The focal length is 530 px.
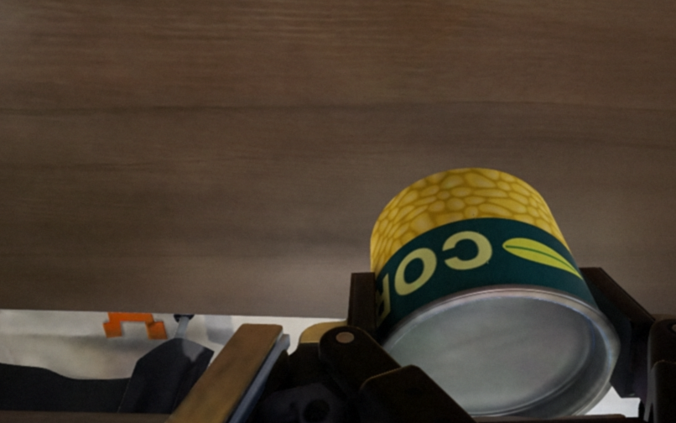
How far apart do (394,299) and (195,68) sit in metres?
0.186

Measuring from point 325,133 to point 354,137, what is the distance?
1.6cm

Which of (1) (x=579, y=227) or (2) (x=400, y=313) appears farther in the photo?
(1) (x=579, y=227)

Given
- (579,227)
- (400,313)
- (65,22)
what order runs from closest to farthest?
(400,313)
(65,22)
(579,227)

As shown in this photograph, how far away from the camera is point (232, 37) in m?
0.264

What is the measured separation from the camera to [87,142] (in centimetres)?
29.9

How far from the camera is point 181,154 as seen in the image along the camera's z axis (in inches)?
11.87

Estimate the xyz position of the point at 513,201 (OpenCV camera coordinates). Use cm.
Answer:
(5.1, -0.3, 15.1)

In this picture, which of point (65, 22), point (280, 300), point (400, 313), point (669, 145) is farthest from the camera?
point (280, 300)

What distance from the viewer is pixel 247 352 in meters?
0.108

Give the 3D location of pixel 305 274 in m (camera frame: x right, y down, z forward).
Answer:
(-0.021, 0.041, 0.347)

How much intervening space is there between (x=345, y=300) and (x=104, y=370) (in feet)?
4.506

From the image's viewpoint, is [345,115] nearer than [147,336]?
Yes

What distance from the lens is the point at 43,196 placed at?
0.320 metres

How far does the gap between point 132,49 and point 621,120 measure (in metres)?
0.257

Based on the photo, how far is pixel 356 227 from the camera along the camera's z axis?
32.5cm

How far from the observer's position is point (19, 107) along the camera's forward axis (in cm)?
28.9

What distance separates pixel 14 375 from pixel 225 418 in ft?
4.133

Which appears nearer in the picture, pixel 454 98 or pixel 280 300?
pixel 454 98

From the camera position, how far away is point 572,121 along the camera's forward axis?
0.281 m

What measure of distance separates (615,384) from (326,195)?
0.668 feet

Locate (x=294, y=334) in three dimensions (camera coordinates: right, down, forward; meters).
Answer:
(-0.112, 0.323, 1.400)

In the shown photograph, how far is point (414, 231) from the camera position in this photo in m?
0.150
